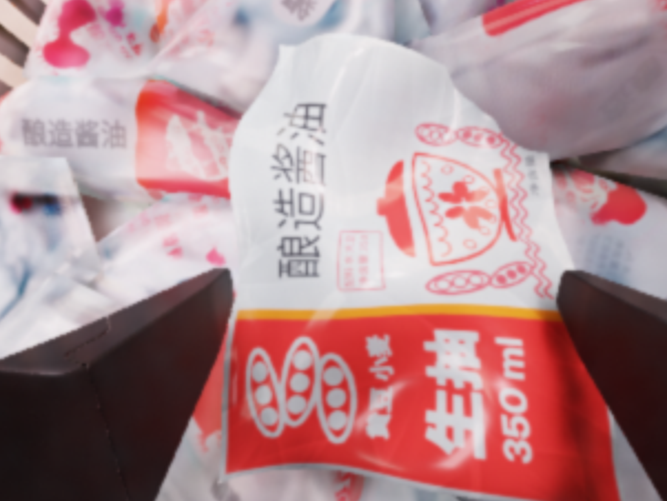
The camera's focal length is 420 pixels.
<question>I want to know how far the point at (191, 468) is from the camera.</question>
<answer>around 13.4 cm</answer>
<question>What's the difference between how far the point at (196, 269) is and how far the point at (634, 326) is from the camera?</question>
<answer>around 11.4 cm</answer>
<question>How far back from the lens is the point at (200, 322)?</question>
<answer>around 9.2 cm</answer>
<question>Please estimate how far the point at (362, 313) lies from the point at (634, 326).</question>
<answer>around 5.9 cm</answer>
